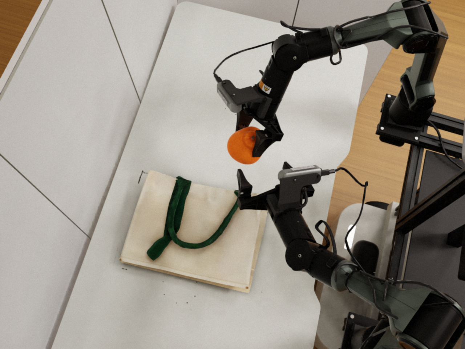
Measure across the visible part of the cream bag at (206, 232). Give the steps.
True span ≈ 32.8 cm
Edge pixels: (133, 215), (260, 245)
Span in pixels = √((260 - 133)² + (245 - 215)²) = 130 px
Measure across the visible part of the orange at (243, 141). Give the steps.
True span ≈ 7.9 cm
Edge pixels: (243, 128), (244, 164)
Span in pixels = √((244 - 243)² + (164 - 128)²) = 36 px
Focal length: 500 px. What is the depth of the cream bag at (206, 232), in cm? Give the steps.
Depth = focal length · true span / span in pixels = 500 · 32.8 / 130 = 126.2 cm
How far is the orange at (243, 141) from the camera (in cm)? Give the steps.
Depth = focal length · true span / span in pixels = 500 · 7.9 / 36 = 109.7 cm
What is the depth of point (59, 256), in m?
1.158
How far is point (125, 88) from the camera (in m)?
1.298
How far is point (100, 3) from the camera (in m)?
1.050
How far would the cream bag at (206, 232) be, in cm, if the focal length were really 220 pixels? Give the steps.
Depth = focal length · true span / span in pixels = 220 · 32.8 / 130 = 55.5 cm
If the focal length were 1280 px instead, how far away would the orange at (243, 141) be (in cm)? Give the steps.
Depth = focal length · true span / span in pixels = 1280 · 7.9 / 36 = 280.9 cm
